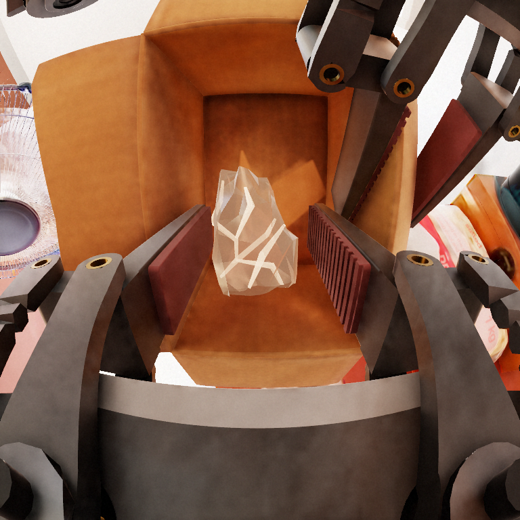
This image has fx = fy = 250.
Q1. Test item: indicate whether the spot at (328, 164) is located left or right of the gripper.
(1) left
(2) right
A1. 2

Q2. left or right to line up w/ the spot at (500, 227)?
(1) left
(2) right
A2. 2

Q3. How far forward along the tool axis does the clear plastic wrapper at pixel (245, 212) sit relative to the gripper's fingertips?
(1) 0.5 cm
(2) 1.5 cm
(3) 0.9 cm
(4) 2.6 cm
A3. 4

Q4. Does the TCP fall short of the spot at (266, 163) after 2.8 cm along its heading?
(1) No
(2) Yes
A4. 2

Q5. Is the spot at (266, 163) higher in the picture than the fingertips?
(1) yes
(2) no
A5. 1

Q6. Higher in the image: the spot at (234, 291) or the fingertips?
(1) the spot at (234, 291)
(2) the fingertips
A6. 2

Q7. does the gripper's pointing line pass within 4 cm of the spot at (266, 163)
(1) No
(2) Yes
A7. 2

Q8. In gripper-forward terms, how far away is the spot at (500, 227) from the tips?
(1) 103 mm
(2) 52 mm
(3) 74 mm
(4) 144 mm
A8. 1

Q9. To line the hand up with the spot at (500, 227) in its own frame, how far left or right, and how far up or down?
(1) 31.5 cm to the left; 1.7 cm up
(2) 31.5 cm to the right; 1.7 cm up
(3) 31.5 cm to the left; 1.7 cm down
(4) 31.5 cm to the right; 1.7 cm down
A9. 4

